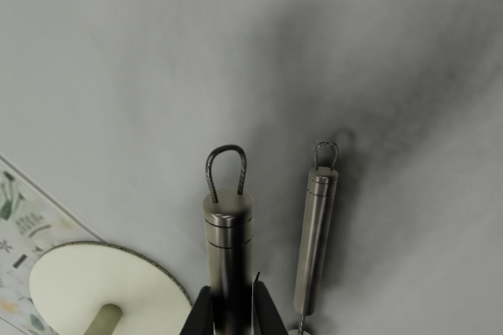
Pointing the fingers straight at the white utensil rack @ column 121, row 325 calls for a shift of 101 mm to the left and 126 mm down.
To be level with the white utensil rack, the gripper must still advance 63 mm.
